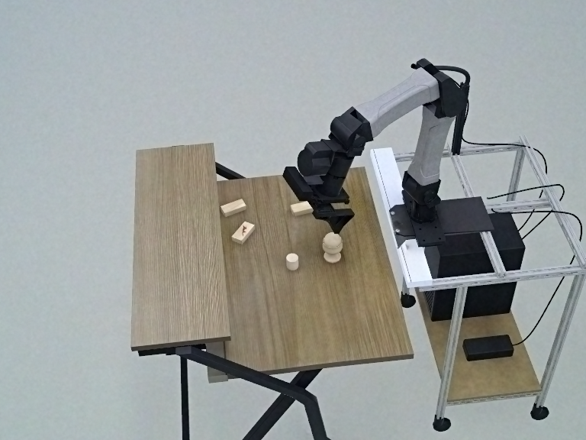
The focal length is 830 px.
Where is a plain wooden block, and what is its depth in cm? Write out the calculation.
Location: (229, 211)
Endpoints: (222, 212), (244, 203)
Size in the image = sqrt((244 - 222)^2 + (212 - 203)^2) = 24 px
Physical size: about 6.4 cm
Depth = focal length * physical size / size in the image = 830 * 6.4 / 24 = 221.3 cm
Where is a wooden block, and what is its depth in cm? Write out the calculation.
Location: (243, 235)
Endpoints: (235, 242), (250, 223)
Size in the image = sqrt((250 - 235)^2 + (242 - 223)^2) = 24 px
Physical size: about 6.4 cm
Depth = focal length * physical size / size in the image = 830 * 6.4 / 24 = 221.3 cm
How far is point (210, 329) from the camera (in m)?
1.722
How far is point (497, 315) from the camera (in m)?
2.590
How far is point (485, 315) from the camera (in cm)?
258.9
